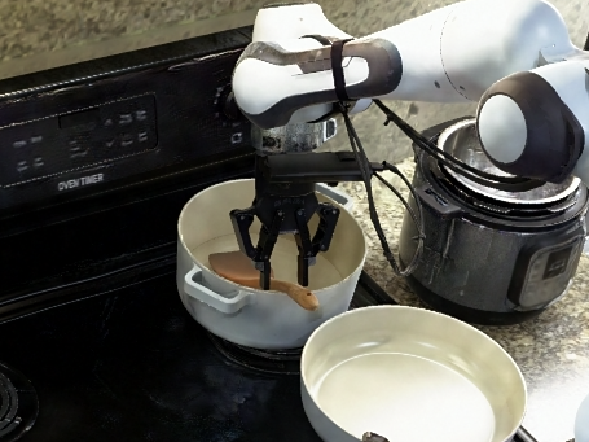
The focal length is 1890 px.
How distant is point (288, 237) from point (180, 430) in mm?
392

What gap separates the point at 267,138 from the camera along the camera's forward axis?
90.48 inches

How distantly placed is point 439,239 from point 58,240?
1.688ft

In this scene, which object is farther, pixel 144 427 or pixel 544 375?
pixel 544 375

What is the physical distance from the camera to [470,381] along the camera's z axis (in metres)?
2.43

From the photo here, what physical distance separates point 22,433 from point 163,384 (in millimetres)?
199

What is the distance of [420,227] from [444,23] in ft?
1.23

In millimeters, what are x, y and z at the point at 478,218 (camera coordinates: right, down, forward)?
(245, -3, 2519)

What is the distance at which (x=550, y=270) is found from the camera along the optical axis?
2.57 m

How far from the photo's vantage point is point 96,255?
8.242 ft

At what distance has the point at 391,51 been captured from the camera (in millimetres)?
2034

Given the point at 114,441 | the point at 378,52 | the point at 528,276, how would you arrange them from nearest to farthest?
the point at 378,52 → the point at 114,441 → the point at 528,276

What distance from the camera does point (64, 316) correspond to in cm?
242.2

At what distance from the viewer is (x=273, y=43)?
217.2 cm

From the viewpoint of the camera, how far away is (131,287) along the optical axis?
2493mm

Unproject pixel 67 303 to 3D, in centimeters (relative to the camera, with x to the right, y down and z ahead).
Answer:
(-29.3, 10.7, 244.3)

